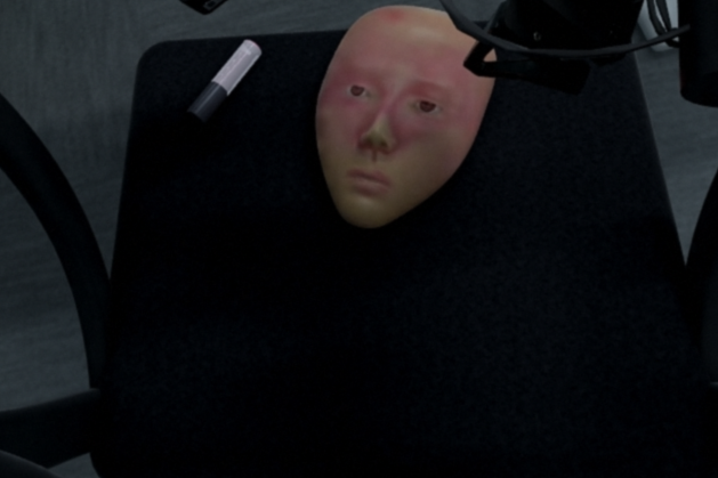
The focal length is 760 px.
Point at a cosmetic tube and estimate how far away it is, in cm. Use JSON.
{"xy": [245, 61], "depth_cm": 68.3}
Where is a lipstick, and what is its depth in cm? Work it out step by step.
Position in the image: (206, 98)
Endpoints: (193, 120), (221, 86)
Span in the image = √((221 - 193)² + (120 - 86)²) = 44 px
True span ≈ 4.0 cm
Depth = focal length · true span / span in the image = 760 · 4.0 / 44 = 69.1 cm
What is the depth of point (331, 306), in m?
0.59
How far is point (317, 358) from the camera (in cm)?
57.1
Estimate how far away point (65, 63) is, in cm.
134.3
